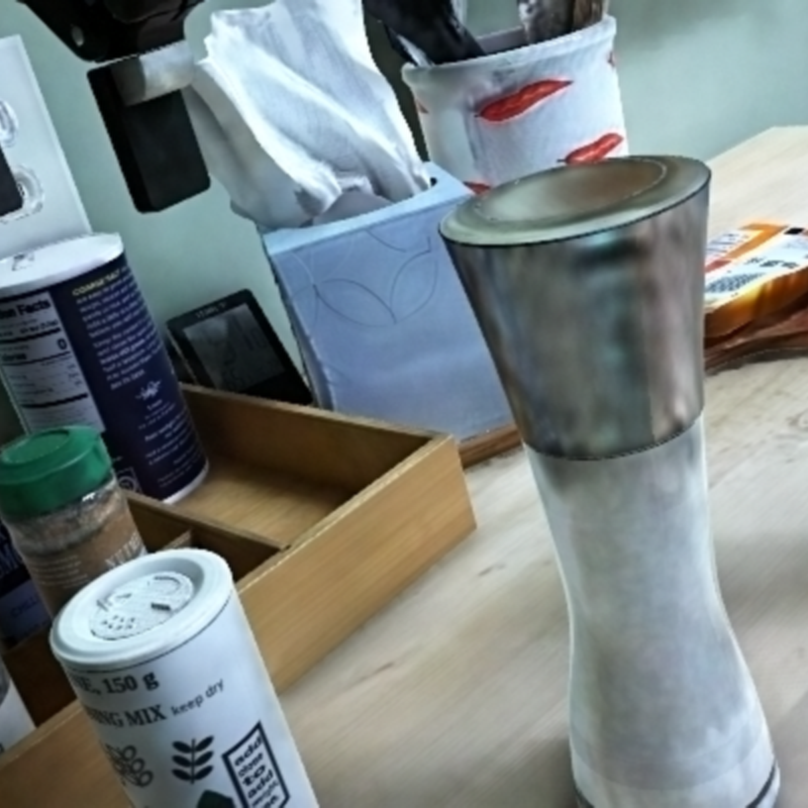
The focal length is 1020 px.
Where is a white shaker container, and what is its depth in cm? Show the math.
Location: (221, 744)
Edges: (94, 732), (265, 668)
Apparent size = sqrt((265 - 94)^2 + (732 - 668)^2) = 183 px
Physical size ≈ 4.7 cm
Distance = focal length * physical size / apparent size = 1020 * 4.7 / 183 = 26.2 cm
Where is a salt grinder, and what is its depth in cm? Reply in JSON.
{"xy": [629, 695], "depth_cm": 28.1}
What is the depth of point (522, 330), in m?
0.235
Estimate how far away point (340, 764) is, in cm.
36.2
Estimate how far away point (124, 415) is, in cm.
53.2
